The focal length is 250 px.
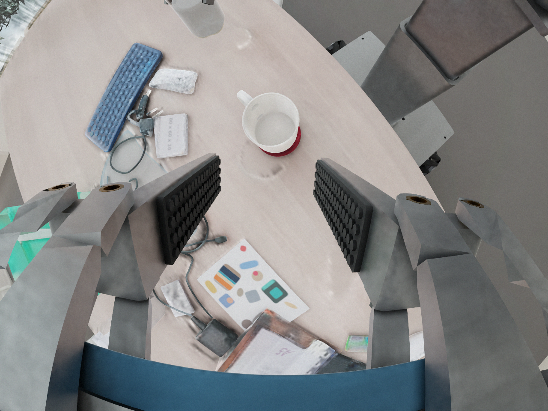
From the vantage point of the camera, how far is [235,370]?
47.4cm

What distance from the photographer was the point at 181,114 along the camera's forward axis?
1.565 ft

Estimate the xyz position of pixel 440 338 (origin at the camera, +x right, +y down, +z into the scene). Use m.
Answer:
(0.013, 0.011, 0.015)

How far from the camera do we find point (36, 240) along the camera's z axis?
1.037 feet

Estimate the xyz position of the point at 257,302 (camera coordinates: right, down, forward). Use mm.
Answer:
(-36, 204, 507)

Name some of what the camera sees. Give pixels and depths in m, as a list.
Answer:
- white mug [276,111]: 0.448 m
- small black charger [215,333]: 0.495 m
- blue keyboard [109,105]: 0.493 m
- pale grey packet [166,79]: 0.477 m
- white rectangular block [177,136]: 0.481 m
- colourful sticker sheet [241,278]: 0.505 m

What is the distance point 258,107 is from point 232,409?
0.43 meters

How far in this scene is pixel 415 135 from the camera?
2.770 feet

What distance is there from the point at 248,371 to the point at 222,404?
59.0 centimetres

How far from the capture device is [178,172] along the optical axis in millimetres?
83

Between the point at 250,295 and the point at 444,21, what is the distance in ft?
1.97

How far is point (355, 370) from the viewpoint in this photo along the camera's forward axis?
1.609ft

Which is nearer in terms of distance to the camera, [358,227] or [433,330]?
[433,330]

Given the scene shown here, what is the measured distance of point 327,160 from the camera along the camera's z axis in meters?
0.12

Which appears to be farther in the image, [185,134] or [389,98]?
[389,98]

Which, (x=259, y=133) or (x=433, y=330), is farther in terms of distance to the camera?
(x=259, y=133)

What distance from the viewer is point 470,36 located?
0.680 feet

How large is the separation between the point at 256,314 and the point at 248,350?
83mm
